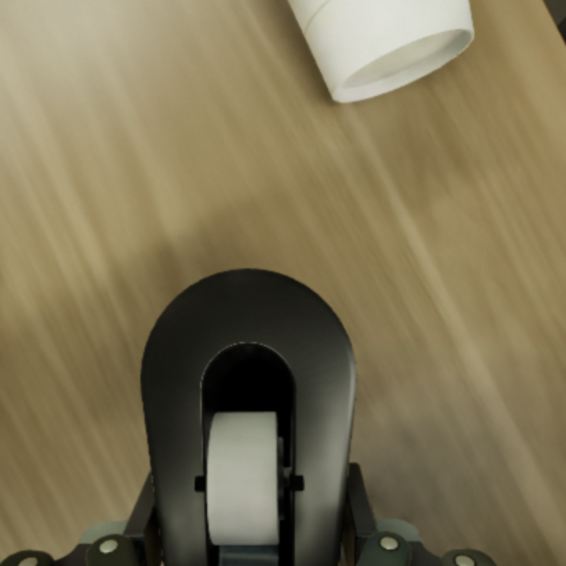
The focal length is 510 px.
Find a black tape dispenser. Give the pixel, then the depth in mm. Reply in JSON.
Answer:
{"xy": [232, 402], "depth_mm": 190}

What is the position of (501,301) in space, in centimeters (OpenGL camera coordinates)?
(10.5, -0.9, -24.8)

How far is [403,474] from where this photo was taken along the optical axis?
235 mm

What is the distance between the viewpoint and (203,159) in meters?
0.25

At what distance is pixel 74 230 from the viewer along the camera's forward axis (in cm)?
24.1

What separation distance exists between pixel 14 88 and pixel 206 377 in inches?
7.20

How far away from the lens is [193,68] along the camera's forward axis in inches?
10.00

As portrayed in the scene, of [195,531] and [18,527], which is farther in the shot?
[18,527]

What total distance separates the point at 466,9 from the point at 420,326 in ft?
0.42

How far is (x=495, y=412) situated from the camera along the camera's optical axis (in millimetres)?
241

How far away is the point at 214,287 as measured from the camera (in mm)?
148

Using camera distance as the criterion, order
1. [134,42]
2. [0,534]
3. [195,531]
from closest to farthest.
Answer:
[195,531] < [0,534] < [134,42]

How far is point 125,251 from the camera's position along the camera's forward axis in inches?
9.50

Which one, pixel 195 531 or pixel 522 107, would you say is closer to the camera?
pixel 195 531

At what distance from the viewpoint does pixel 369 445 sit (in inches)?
9.28

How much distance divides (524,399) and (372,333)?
0.08 metres

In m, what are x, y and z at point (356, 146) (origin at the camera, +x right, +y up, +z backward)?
(0.035, 0.064, -0.254)

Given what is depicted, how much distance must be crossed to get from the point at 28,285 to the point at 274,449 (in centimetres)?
15.5
